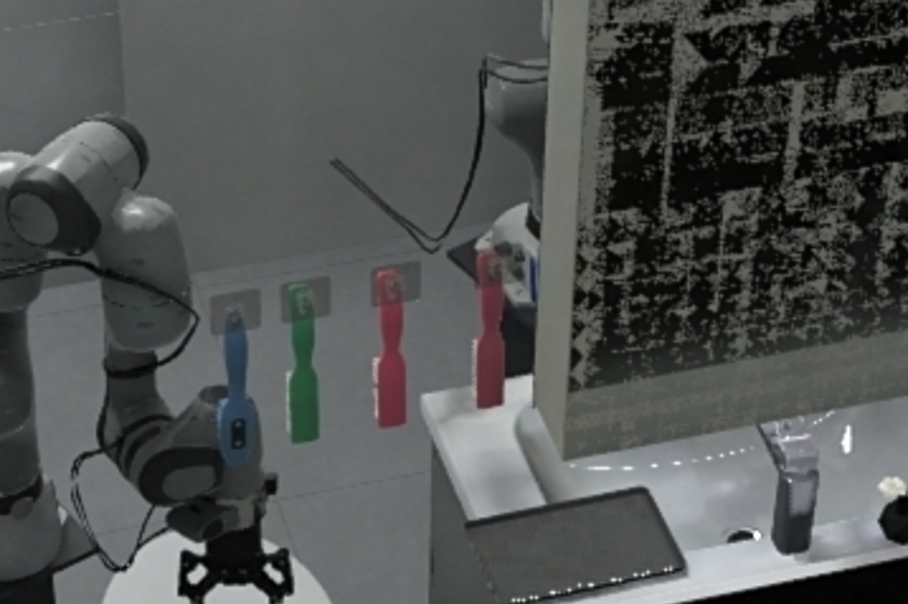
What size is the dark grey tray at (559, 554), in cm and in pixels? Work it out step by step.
Physical size ≈ 26.7 cm
Opposite edges: (481, 565), (669, 526)
Apparent size = √((669 − 481)² + (565 − 526)²) = 192 px
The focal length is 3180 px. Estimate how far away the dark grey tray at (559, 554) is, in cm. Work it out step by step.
Depth = focal length × physical size ÷ apparent size = 3180 × 26.7 ÷ 192 = 442.2 cm
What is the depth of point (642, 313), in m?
3.997
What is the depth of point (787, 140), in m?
3.871
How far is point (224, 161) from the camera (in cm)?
584.2
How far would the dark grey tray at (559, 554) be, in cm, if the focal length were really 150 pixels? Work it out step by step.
Depth = focal length × physical size ÷ apparent size = 150 × 26.7 ÷ 192 = 20.9 cm
